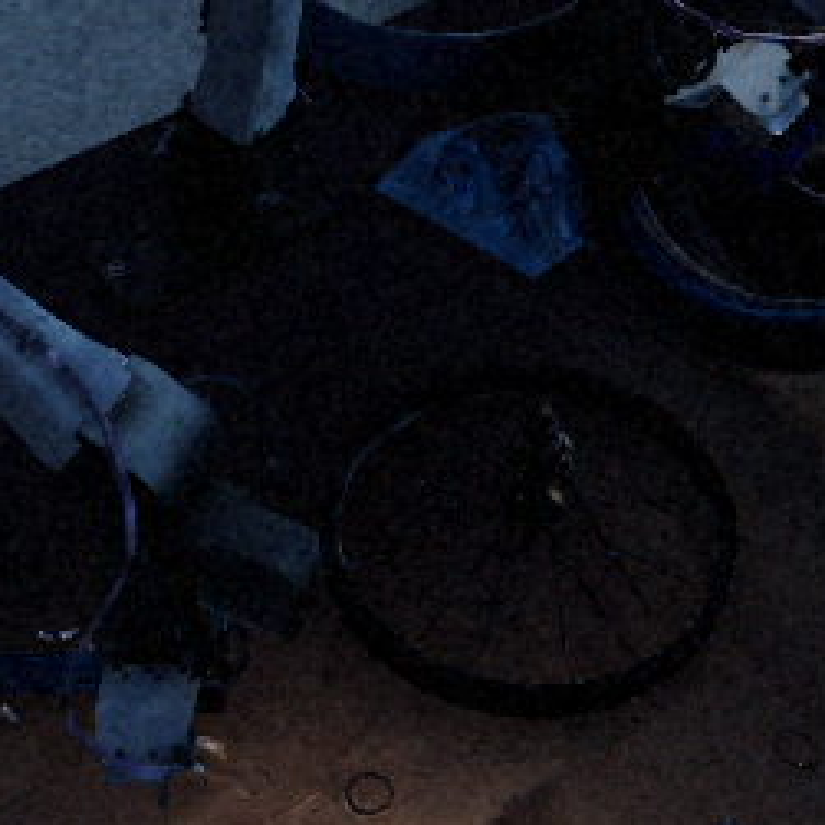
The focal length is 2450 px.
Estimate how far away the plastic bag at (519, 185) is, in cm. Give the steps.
Actual span ≈ 13.6 cm
Endpoints: (431, 135), (574, 216)
Span in pixels = sqrt((574 - 431)^2 + (216 - 135)^2) = 164 px
Distance from the camera = focal length * actual span / span in pixels = 2450 * 13.6 / 164 = 203.2 cm
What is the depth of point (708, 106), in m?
1.464
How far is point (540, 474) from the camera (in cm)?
164.1
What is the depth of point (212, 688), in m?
1.509
